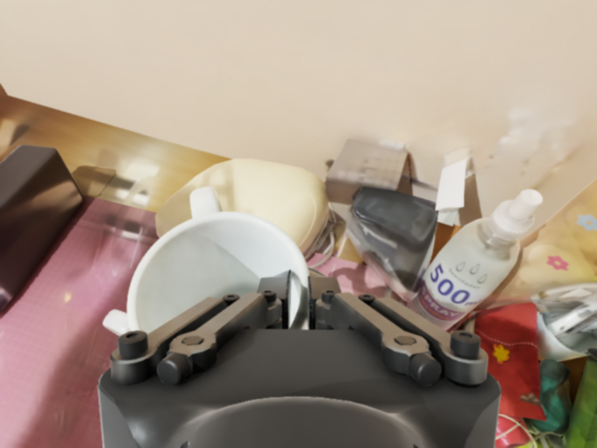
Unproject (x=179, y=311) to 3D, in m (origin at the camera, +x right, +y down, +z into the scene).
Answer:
(-0.072, 0.053, 0.220)

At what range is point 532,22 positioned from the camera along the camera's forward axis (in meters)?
0.34

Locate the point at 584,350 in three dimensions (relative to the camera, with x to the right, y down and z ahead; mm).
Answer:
(322, 142, 411)

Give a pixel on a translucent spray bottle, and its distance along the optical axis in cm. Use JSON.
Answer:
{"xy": [483, 242], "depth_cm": 31.2}

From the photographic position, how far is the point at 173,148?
63.0 centimetres

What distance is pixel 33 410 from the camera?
1.363 ft

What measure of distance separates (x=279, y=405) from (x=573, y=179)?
0.51 meters

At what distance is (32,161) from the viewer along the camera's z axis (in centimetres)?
49.2

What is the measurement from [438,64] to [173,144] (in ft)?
1.45

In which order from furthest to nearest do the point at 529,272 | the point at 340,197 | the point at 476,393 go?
the point at 340,197
the point at 529,272
the point at 476,393

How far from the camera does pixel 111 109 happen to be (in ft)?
2.06

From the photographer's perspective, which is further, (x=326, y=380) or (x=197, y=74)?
(x=197, y=74)

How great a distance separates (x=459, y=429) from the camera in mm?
73

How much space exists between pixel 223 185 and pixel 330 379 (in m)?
0.43

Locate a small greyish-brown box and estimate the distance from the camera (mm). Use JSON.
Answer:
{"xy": [350, 177], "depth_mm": 478}

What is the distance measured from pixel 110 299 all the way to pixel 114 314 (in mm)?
223

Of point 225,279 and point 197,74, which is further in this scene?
point 197,74

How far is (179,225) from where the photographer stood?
0.599 feet

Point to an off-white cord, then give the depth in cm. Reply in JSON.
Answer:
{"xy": [541, 438], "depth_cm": 39.5}

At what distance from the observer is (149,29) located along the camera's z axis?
1.598 ft
